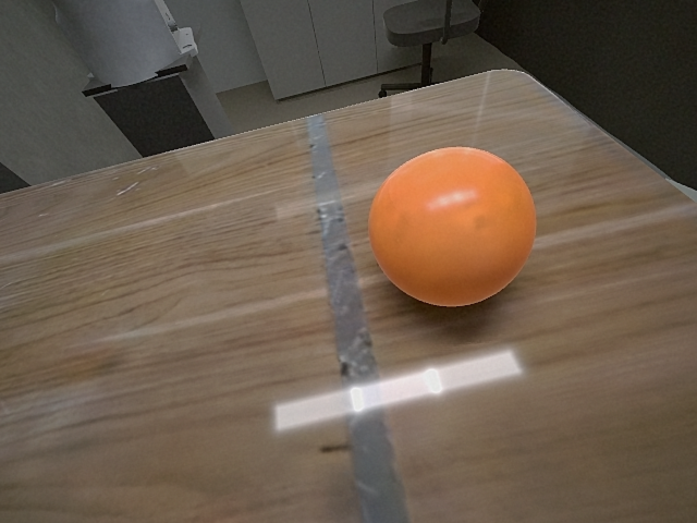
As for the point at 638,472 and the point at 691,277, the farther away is the point at 691,277.
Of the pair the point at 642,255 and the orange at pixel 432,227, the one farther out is the point at 642,255.
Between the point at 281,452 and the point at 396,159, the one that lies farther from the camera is the point at 396,159.
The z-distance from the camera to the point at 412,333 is 15.7 cm.
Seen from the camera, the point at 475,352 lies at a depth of 14.6 cm.
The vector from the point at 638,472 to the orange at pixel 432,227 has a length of 12.2 cm.
